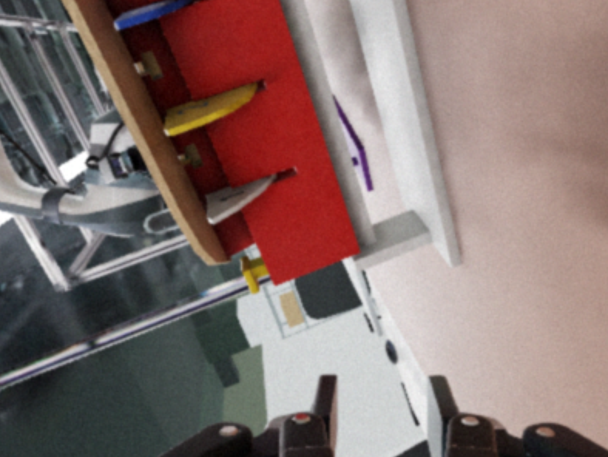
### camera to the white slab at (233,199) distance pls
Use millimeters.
around 431 mm

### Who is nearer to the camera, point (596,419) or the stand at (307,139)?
point (596,419)

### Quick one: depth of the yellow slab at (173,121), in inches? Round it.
around 15 in

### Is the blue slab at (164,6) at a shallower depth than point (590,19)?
no

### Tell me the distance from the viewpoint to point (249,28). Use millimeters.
around 384 mm

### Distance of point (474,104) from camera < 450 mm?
yes

